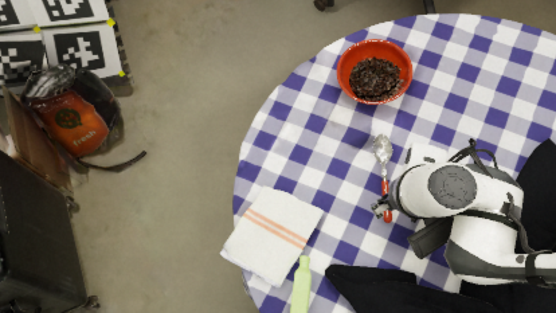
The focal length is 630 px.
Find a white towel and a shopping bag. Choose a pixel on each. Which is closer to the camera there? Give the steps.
White towel: at (285, 234), depth ≈ 132.9 cm
Shopping bag: at (78, 116), depth ≈ 212.7 cm
Compare the depths: 132.9 < 212.7
Answer: white towel
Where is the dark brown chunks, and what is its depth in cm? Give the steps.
Pixel: (383, 67)
Opposite edges: (349, 84), (399, 74)
Size in pixels = sqrt((399 - 349)^2 + (84 - 74)^2) = 51 px
Actual size ≈ 11.4 cm
Distance from the camera = focal length * actual size / size in pixels = 630 * 11.4 / 51 = 140.8 cm
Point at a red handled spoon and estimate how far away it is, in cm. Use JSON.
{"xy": [382, 140], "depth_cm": 137.9}
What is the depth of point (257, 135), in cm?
146.8
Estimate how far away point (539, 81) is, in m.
1.379
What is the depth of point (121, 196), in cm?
227.6
